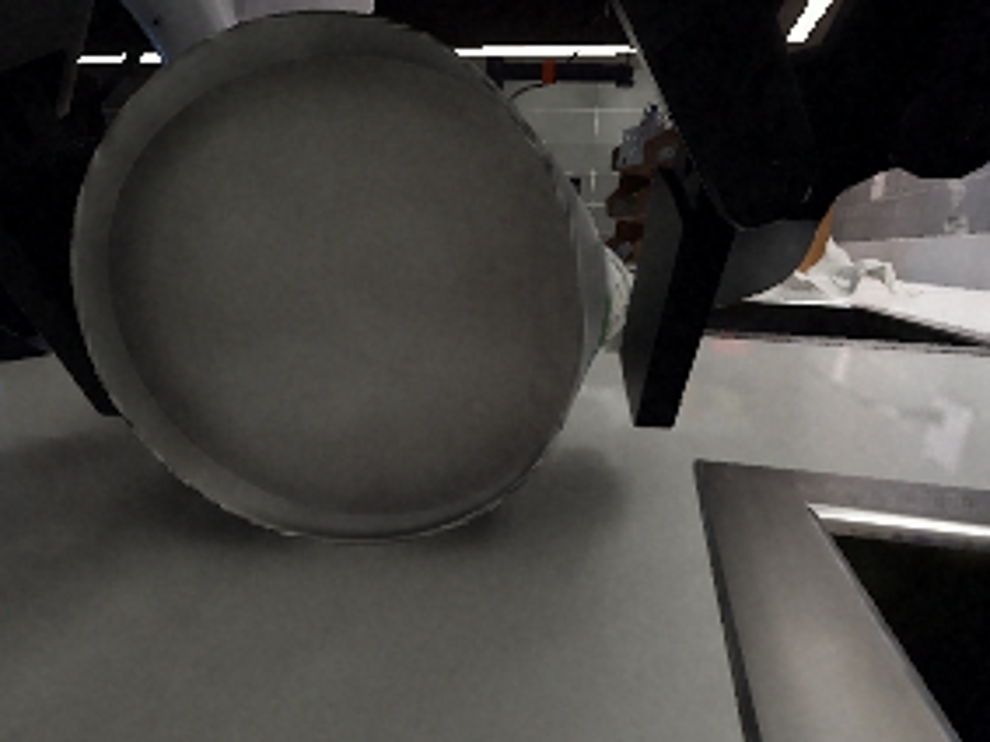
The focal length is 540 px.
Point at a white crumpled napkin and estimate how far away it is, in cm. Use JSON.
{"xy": [834, 260], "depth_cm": 67.4}
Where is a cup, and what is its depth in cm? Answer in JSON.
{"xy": [442, 302], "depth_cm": 7.1}
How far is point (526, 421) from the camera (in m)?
0.076
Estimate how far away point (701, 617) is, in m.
0.062
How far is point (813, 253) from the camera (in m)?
1.228
